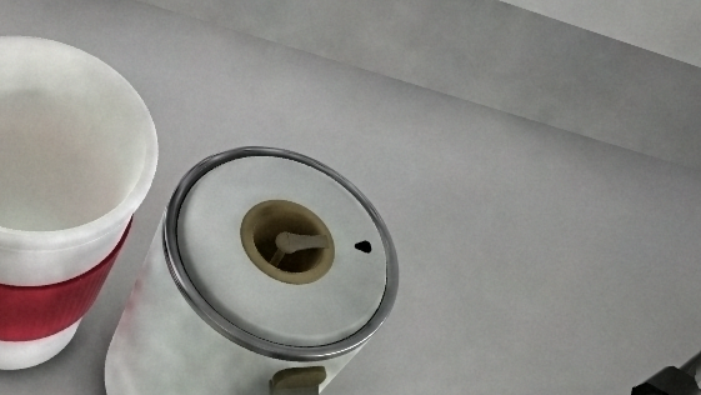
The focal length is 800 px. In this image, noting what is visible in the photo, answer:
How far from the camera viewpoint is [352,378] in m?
0.437

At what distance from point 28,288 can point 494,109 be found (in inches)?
16.17

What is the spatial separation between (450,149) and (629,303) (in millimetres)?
155

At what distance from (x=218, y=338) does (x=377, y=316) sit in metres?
0.060

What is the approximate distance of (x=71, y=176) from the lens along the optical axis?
34.7 cm

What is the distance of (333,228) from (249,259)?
0.039 m

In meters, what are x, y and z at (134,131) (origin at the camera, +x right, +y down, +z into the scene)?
(-0.082, -0.025, 0.301)

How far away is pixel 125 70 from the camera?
19.41 inches

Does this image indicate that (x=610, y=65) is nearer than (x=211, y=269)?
No

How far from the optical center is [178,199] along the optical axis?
0.947ft

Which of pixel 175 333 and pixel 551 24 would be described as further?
pixel 551 24

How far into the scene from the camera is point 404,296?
0.483 metres

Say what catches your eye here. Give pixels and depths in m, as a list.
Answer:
- white travel cup [71,148]: 0.334 m

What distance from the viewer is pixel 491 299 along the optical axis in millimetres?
509

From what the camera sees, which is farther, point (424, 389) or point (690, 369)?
point (424, 389)

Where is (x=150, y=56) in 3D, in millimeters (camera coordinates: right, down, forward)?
(-127, -90, 508)

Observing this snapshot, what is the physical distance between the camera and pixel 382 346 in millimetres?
456

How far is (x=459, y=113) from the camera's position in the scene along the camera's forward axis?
59.6 centimetres
